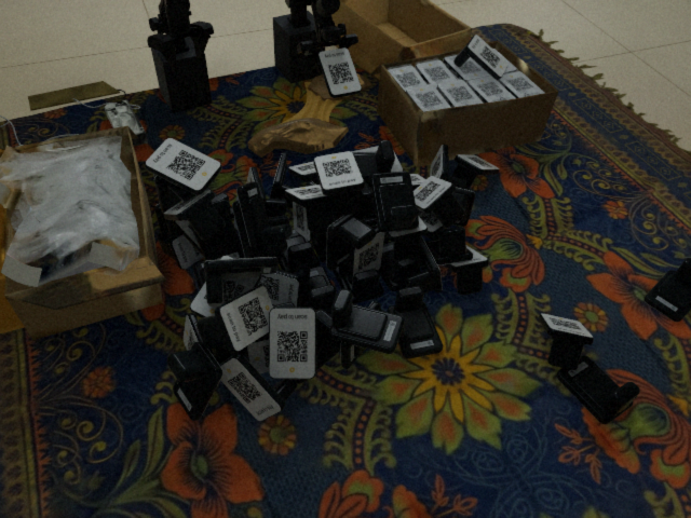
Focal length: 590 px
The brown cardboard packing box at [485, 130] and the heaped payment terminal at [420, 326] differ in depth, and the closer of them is the heaped payment terminal.
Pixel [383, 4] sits 8.0 ft from the camera.
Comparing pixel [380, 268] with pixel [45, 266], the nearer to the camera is pixel [45, 266].
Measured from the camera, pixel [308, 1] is 6.5 ft away.
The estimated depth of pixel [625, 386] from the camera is 4.2 ft.
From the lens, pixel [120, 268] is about 4.2 ft away.
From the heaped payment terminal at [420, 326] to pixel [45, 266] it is 2.8 ft.
